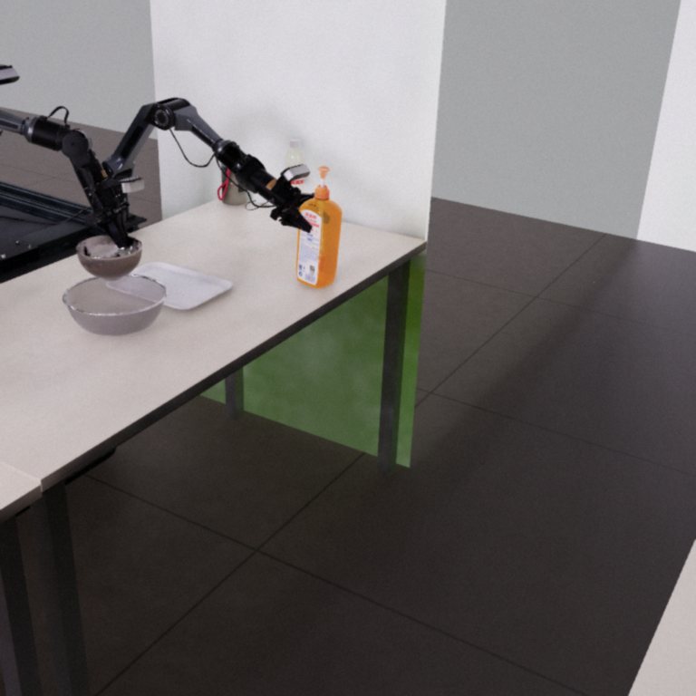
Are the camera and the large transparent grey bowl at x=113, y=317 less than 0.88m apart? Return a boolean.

False

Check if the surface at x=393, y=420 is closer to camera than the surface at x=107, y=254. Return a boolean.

False

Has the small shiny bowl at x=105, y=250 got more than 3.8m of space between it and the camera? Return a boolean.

False

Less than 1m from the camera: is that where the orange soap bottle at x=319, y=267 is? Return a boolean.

False

